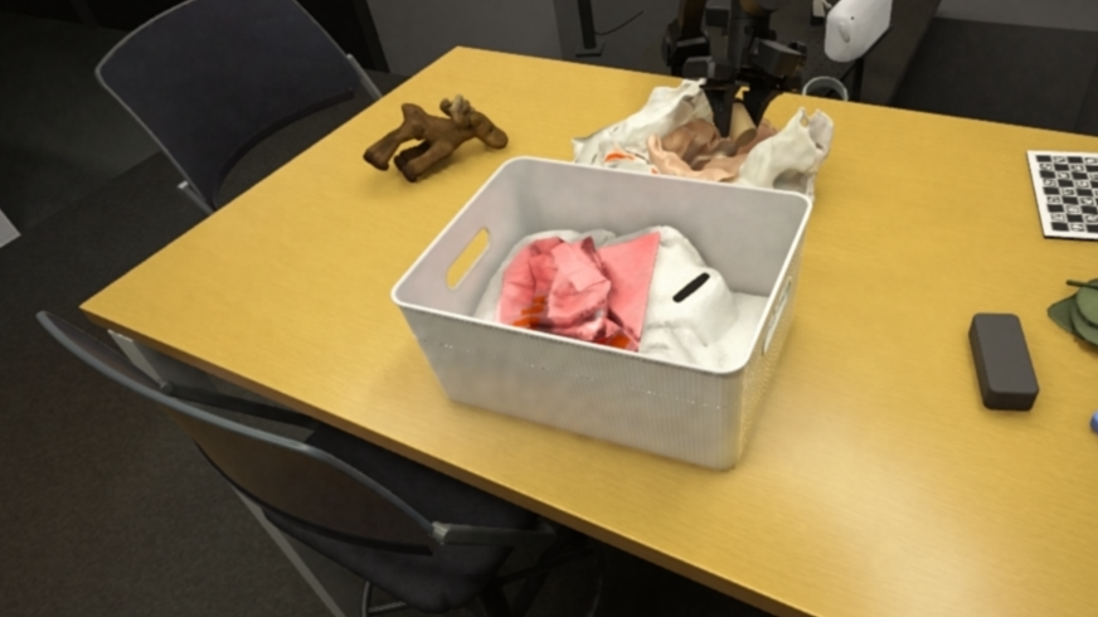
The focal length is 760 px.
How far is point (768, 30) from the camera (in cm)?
104.6
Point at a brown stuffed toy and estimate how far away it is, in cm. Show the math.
Location: (474, 121)
Edges: (364, 159), (483, 114)
Size in pixels = √((483 − 364)² + (159 − 114)²) = 127 px
True size ≈ 20.7 cm
Distance = focal length × true size / size in pixels = 760 × 20.7 / 127 = 123.9 cm
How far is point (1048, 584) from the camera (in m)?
0.674
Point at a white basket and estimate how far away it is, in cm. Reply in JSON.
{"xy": [667, 406], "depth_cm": 73.9}
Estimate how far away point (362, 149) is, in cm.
136.6
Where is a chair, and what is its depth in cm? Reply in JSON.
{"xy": [417, 530], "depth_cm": 84.5}
